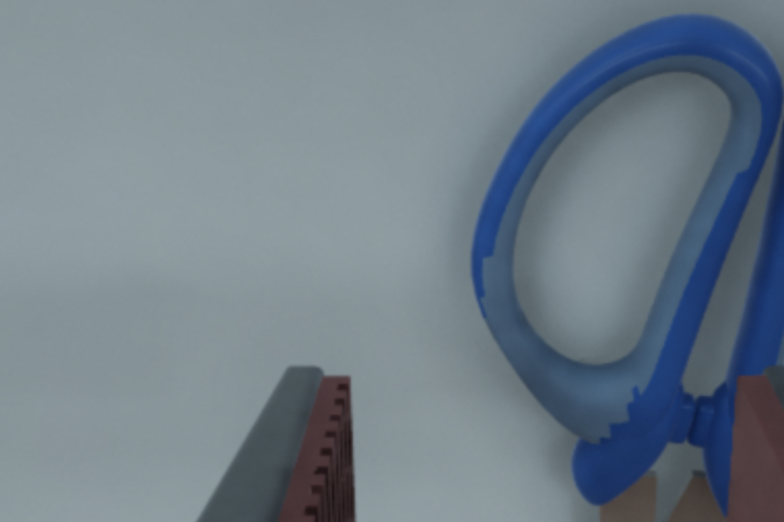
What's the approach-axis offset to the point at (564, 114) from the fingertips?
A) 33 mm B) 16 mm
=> A) 33 mm
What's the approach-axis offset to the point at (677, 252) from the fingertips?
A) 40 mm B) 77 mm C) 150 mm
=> A) 40 mm
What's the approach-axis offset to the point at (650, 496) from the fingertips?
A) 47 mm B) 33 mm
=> A) 47 mm
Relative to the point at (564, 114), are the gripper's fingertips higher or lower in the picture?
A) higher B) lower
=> B) lower
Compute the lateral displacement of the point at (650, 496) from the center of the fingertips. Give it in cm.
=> Right 1.9 cm
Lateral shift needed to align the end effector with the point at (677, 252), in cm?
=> Right 2.0 cm
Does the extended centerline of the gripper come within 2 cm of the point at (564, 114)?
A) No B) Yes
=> A) No
